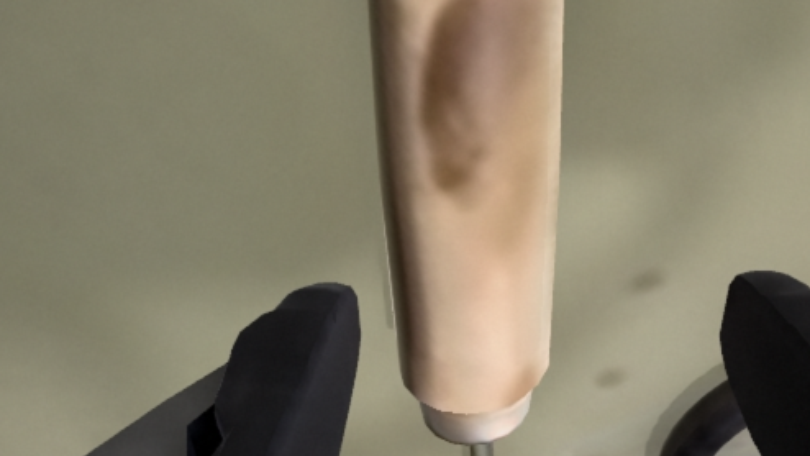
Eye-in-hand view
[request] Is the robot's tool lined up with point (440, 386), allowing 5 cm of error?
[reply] yep
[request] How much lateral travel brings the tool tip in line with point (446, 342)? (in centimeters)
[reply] left: 1 cm
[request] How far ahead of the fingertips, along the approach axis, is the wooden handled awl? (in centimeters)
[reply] 3 cm
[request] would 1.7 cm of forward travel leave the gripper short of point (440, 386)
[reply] yep
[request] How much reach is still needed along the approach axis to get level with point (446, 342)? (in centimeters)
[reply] 3 cm
